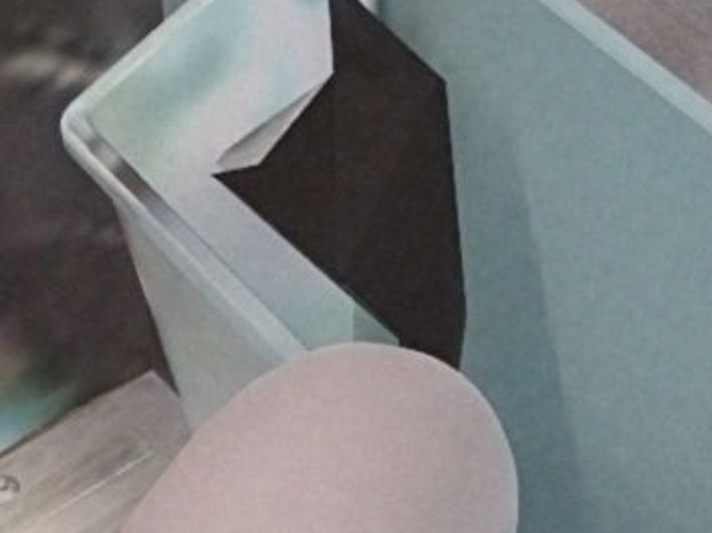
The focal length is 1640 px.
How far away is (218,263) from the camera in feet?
0.746

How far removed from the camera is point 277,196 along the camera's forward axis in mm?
250

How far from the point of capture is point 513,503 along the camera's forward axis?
161 millimetres

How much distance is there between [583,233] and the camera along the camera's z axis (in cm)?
24.8

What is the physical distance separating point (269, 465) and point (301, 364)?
1.8 cm

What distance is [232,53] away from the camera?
0.847 ft

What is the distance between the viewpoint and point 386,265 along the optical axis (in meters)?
0.245

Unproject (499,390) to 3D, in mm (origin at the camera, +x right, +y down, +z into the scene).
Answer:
(25, 22, 286)

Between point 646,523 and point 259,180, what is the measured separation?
0.279ft

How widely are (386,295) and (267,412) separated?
0.113 metres

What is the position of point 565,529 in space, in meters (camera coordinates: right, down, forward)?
(0.037, 0.047, 0.288)

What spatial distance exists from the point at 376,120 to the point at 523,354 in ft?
0.169

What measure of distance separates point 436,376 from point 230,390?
118 millimetres

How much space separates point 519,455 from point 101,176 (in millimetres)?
95

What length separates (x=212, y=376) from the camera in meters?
0.268

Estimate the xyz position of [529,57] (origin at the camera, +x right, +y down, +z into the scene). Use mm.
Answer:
(26, -31, 241)

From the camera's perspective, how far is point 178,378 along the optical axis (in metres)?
0.288

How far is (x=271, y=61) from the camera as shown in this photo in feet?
0.868
